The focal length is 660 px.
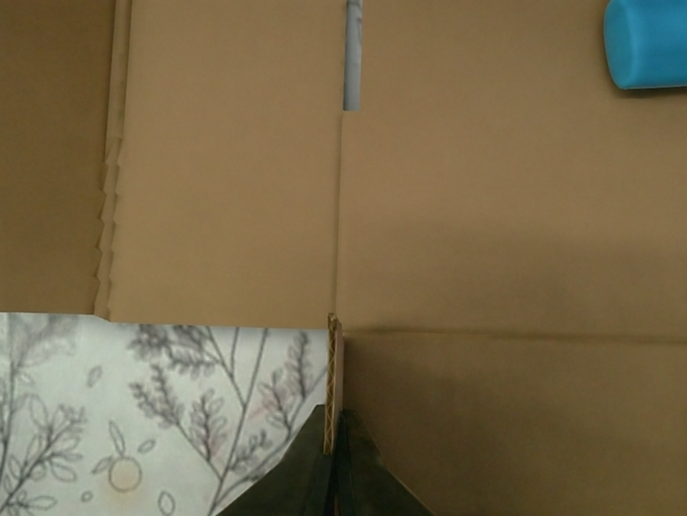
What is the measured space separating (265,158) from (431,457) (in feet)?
0.298

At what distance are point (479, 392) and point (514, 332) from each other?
19 millimetres

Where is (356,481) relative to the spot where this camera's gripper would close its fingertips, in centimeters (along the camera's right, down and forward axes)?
(0.4, 0.4, -4.1)

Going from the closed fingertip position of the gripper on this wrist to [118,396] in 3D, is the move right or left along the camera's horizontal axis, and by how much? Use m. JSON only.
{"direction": "left", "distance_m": 0.060}

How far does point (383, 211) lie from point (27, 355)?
0.106 m

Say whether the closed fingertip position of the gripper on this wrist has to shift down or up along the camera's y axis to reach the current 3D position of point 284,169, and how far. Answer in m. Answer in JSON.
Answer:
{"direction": "up", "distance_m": 0.055}

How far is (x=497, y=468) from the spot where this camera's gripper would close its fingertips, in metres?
0.053

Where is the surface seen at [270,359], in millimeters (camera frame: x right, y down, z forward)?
(-20, 28, 182)

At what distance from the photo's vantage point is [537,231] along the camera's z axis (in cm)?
17.9

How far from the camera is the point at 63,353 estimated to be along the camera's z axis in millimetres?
182

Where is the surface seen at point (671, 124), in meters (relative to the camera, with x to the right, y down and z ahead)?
(0.091, -0.037, 0.182)

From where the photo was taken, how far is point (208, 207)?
0.589 ft

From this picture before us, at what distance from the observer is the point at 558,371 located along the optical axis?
174mm

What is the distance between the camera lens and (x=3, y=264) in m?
0.162

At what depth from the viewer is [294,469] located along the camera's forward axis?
105 mm

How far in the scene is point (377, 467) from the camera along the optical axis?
0.361 ft

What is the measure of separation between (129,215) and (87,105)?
3.1 cm

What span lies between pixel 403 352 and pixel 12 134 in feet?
0.374

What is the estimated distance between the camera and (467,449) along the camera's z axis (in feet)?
0.556

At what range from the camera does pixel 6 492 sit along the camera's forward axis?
17.9 cm

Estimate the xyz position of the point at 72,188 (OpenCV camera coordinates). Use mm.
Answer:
(-72, -18, 174)

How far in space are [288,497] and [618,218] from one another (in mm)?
127
